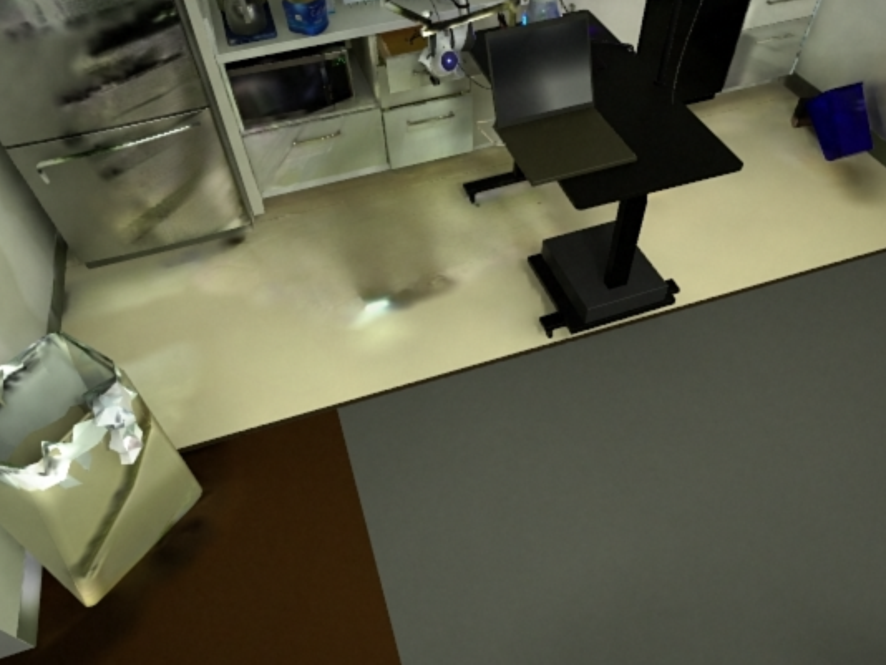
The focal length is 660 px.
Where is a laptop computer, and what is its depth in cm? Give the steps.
Pixel: (523, 95)
Edge pixels: (527, 23), (566, 178)
Size in the image = sqrt((566 - 527)**2 + (178 - 23)**2) = 160 px
Real size ~ 55.1 cm
Distance from the camera = focal length * real size / size in the image = 660 * 55.1 / 160 = 227.3 cm
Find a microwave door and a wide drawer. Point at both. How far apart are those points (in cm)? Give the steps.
Microwave door: pixel (253, 100), depth ~ 302.6 cm
Wide drawer: pixel (360, 143), depth ~ 330.7 cm
Gap in the image plane ~ 47.7 cm
Depth gap = 330.7 - 302.6 = 28.1 cm
Straight-line distance = sqrt(gap in the image plane**2 + depth gap**2) = sqrt(47.7**2 + 28.1**2) = 55.4 cm
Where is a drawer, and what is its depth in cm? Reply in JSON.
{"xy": [745, 60], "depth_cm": 367.1}
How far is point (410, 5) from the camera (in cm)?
296.5
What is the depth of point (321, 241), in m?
3.24
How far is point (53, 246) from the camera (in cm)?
313.0
